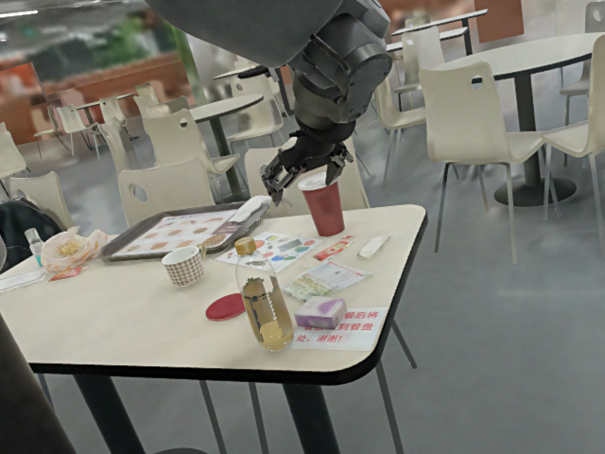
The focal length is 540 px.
- Which is more close to camera, the dark serving tray @ (104, 257) or the white cup @ (183, 272)? Answer in a sentence.
- Between the dark serving tray @ (104, 257) and the white cup @ (183, 272), the lens is nearest to the white cup.
- how about the point at (54, 175), is it farther than 1.2 m from the camera
- yes
- For this image, determine the depth of the clear plastic bottle @ (272, 338). Measure in meters. Answer in a sentence.
- The distance from the camera to the clear plastic bottle @ (272, 338) is 0.81 m.
- Looking at this photo, what's the depth of the small red packet @ (327, 255) in meters? Answer in a sentence.
- The small red packet @ (327, 255) sits 1.08 m from the camera.
